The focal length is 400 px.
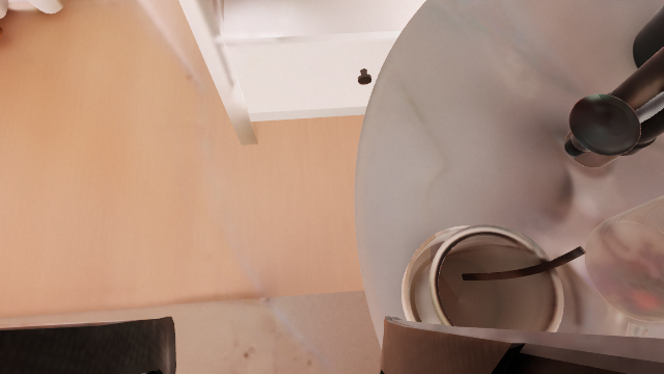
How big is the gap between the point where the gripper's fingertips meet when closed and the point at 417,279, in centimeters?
27.5

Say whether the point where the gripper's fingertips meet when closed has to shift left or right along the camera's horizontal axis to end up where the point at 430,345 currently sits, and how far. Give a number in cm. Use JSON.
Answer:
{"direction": "right", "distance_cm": 2.2}

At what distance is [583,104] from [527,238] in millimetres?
90

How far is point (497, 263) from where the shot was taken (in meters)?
0.310

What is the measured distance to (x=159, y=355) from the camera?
73mm

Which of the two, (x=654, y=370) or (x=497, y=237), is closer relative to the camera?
(x=654, y=370)

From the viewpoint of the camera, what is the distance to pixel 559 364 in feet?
0.074

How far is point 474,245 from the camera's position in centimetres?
29.9

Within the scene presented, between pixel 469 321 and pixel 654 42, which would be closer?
pixel 469 321

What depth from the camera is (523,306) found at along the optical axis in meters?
0.288

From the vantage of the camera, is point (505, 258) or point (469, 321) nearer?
point (505, 258)

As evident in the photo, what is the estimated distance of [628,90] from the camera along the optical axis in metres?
0.311

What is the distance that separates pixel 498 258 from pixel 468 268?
1.59 inches

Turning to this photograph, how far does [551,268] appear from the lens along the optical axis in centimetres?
25.3

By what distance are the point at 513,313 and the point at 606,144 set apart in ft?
0.481

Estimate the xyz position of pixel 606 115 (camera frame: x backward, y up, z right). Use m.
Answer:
(-0.218, 0.039, 0.149)

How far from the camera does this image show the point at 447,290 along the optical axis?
0.333 meters

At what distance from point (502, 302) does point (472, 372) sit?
328 mm

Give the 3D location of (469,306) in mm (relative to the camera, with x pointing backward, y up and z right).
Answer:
(-328, -98, 113)

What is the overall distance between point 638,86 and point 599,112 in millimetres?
123

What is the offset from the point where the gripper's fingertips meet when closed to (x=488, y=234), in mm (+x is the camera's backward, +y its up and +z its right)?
(-186, 2, 116)

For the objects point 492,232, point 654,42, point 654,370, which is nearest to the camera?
point 654,370

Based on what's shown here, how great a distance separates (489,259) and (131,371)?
11.68 inches

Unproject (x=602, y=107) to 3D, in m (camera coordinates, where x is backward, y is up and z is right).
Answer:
(-0.220, 0.044, 0.148)

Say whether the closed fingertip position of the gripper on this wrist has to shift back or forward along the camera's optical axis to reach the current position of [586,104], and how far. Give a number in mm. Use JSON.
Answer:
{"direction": "forward", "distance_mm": 140}

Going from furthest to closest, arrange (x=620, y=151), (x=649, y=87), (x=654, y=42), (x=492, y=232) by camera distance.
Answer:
(x=654, y=42), (x=649, y=87), (x=492, y=232), (x=620, y=151)

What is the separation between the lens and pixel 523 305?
288mm
